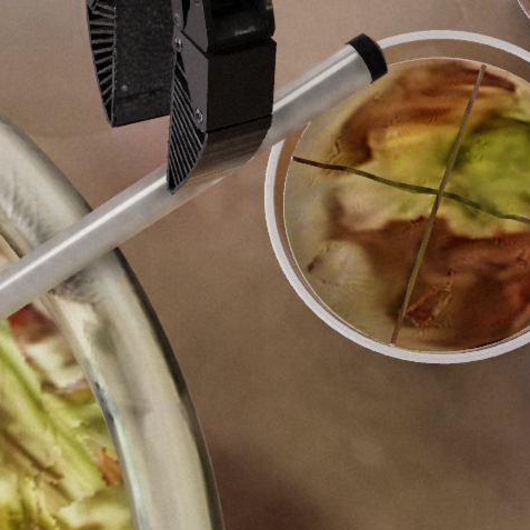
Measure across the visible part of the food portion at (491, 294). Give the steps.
Actual size ≈ 5.5 cm
Edge pixels: (474, 347), (516, 221)
Apparent size = √((516 − 474)² + (347 − 221)²) = 133 px
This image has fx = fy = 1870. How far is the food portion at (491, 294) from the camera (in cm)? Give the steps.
Distance = focal length × actual size ÷ apparent size = 1870 × 5.5 ÷ 133 = 77.3 cm
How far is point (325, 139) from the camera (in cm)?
79.8
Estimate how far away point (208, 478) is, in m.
0.682
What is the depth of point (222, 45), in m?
0.616
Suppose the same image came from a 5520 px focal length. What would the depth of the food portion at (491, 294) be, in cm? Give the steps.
Distance = focal length × actual size ÷ apparent size = 5520 × 5.5 ÷ 133 = 228.3 cm
